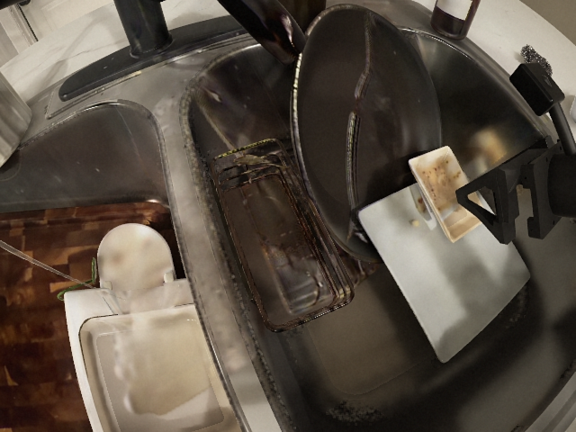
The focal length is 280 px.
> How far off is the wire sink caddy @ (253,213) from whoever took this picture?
27.9 cm
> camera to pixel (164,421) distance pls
19.8 cm
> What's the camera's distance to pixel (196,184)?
18.4 cm
